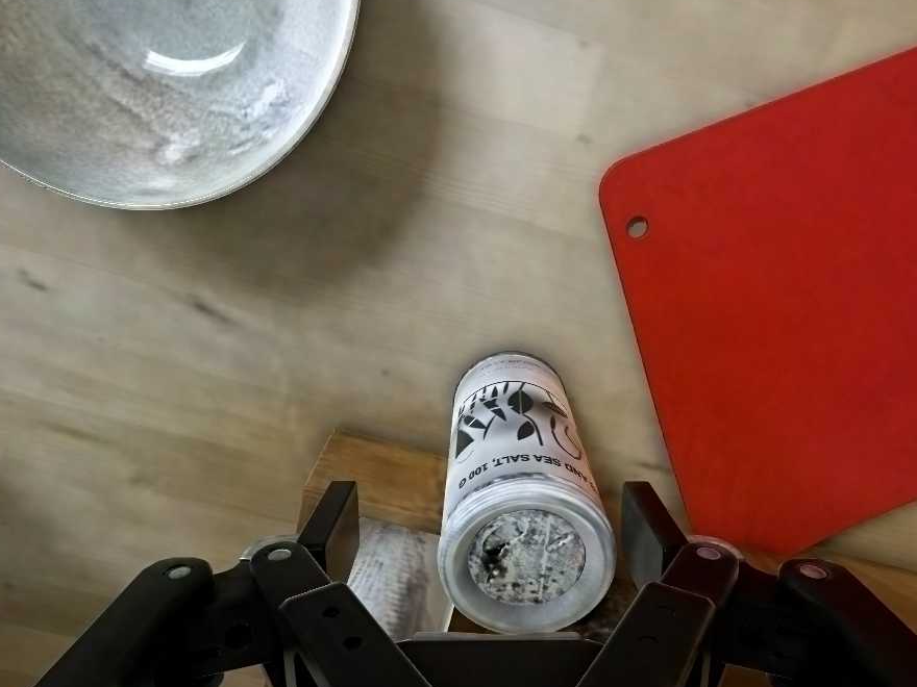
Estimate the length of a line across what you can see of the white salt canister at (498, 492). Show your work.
Physical span ≈ 4.5 cm
Endpoints: (445, 492), (597, 492)
Apparent span = 597 − 445 = 152 px
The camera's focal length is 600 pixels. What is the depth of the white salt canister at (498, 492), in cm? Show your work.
Distance from the camera = focal length × physical span ÷ apparent span = 600 × 4.5 ÷ 152 = 17.8 cm
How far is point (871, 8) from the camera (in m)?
0.213
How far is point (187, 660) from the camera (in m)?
0.120
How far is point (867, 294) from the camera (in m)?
0.245
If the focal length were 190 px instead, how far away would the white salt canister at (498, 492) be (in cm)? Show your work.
Distance from the camera = focal length × physical span ÷ apparent span = 190 × 4.5 ÷ 152 = 5.6 cm
